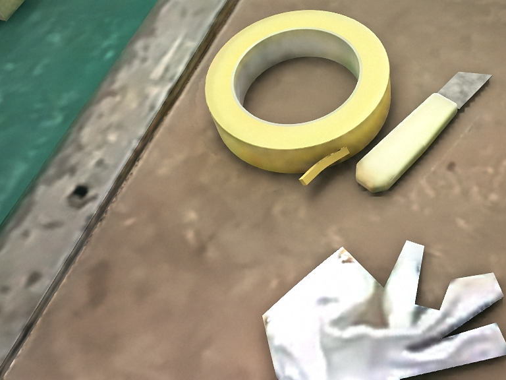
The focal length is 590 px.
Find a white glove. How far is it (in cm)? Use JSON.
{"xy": [375, 338], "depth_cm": 26.9}
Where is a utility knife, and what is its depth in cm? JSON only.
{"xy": [408, 147], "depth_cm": 33.1}
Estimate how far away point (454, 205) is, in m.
0.318
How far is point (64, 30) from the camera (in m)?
0.427
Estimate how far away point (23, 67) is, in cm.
41.1
